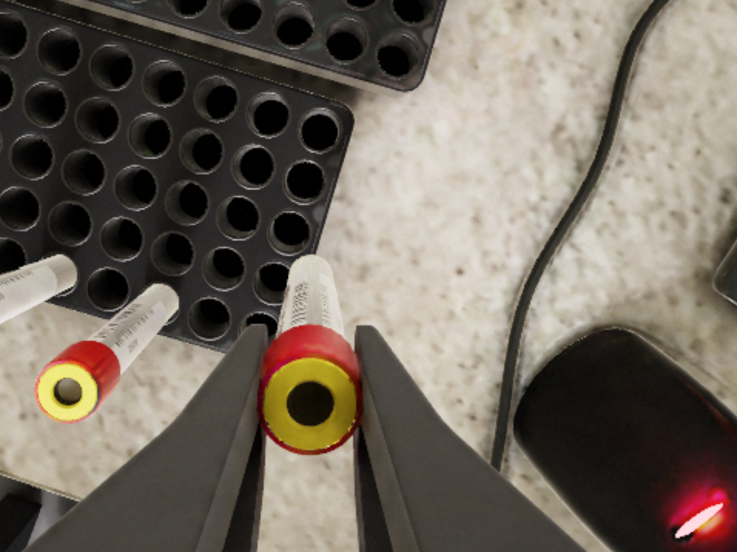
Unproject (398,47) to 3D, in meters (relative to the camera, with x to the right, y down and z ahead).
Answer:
(0.011, -0.083, 0.241)

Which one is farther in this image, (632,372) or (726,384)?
(726,384)

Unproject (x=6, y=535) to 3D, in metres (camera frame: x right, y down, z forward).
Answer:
(-0.459, 0.329, 0.852)

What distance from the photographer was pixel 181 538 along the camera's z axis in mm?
57

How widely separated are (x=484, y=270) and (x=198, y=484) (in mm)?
206

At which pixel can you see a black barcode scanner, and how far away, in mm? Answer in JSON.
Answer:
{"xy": [615, 427], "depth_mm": 236}

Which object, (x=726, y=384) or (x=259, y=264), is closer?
(x=259, y=264)

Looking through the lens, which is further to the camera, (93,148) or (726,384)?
(726,384)

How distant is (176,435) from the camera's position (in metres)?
0.073

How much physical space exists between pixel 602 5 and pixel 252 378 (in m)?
0.220

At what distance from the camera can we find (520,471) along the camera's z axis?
27.4cm

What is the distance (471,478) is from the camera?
0.068 meters

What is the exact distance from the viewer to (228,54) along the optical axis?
0.786 ft

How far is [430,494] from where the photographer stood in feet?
0.213

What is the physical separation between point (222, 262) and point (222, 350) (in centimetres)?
3.5

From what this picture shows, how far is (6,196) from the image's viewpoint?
0.223m

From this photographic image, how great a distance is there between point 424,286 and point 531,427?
64mm

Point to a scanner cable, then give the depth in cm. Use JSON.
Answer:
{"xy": [508, 376], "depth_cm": 26.2}

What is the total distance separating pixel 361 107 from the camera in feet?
0.809
